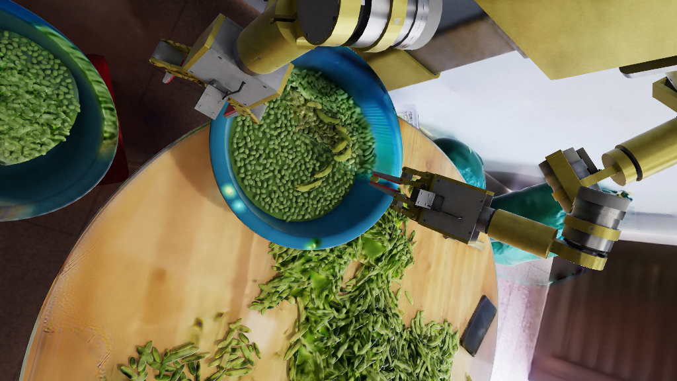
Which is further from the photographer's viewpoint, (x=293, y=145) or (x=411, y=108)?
(x=411, y=108)

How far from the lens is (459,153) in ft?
6.538

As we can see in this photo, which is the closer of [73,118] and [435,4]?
[435,4]

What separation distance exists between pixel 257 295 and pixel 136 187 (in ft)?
1.016

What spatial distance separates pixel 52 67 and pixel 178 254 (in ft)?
1.481

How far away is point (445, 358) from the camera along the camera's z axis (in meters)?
1.114

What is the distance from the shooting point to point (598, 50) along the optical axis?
0.724 m

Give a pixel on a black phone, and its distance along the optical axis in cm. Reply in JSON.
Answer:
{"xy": [476, 326], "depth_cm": 120.9}

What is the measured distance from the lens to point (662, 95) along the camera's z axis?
2.917ft

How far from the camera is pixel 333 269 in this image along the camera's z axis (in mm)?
904

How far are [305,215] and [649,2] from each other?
650mm

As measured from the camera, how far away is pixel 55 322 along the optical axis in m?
0.654

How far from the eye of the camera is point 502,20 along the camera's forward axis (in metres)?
0.736

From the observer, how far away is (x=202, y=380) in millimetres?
783

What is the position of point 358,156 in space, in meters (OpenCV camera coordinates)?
(0.044, -0.075, 0.917)

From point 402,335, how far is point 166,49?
843 mm

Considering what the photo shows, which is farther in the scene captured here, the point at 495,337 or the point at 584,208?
the point at 495,337

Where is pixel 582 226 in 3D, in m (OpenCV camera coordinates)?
(0.328, 0.048, 0.561)
